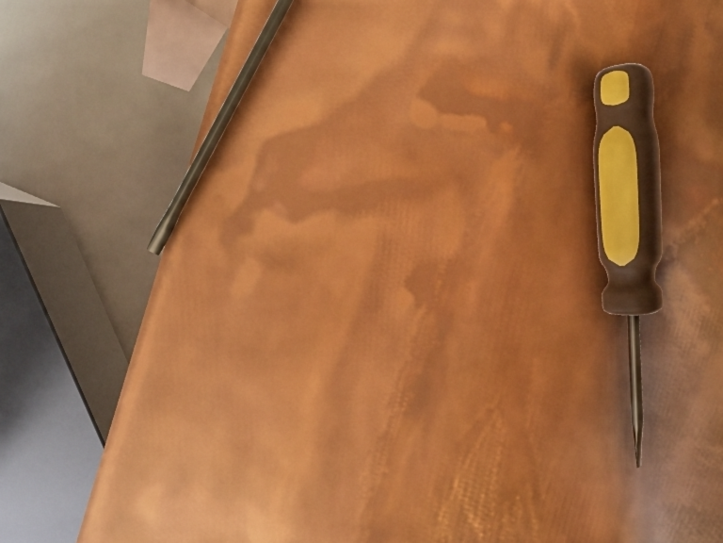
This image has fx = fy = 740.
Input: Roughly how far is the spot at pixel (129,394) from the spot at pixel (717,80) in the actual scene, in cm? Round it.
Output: 23 cm
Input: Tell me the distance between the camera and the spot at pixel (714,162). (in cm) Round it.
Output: 26 cm
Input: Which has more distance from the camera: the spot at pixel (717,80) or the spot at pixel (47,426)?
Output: the spot at pixel (47,426)
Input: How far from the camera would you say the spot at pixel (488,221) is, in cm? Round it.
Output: 26 cm
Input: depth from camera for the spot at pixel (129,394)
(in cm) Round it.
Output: 24 cm
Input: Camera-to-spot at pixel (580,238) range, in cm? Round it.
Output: 26 cm
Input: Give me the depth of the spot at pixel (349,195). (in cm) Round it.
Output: 25 cm
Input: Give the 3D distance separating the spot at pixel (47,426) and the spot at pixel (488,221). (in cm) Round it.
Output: 59 cm
